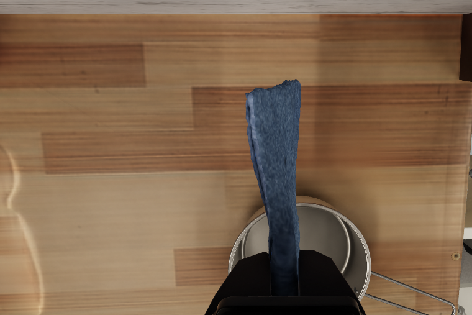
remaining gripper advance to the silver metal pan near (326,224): 16.8 centimetres
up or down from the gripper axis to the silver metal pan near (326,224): Down
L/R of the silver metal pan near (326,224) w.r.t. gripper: Right
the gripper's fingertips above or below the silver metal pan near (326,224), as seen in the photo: Below
